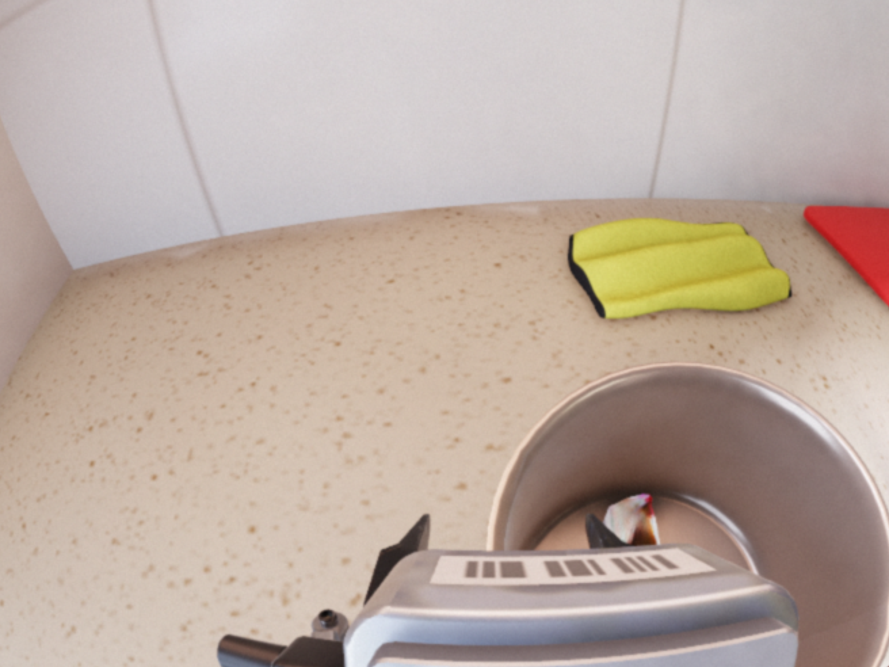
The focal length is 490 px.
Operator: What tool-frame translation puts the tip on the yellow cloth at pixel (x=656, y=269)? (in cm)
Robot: Right 16.8cm, up 7.0cm, forward 33.4cm
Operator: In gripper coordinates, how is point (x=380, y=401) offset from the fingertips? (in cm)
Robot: Left 10.0cm, down 3.3cm, forward 21.8cm
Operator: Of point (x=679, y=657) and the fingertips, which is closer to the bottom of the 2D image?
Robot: Point (x=679, y=657)
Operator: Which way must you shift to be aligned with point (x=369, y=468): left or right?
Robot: Left
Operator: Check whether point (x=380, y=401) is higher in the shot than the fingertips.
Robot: Yes
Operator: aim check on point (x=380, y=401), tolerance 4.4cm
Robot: No
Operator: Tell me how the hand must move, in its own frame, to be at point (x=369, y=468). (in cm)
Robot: Left 10.0cm, down 6.8cm, forward 16.4cm
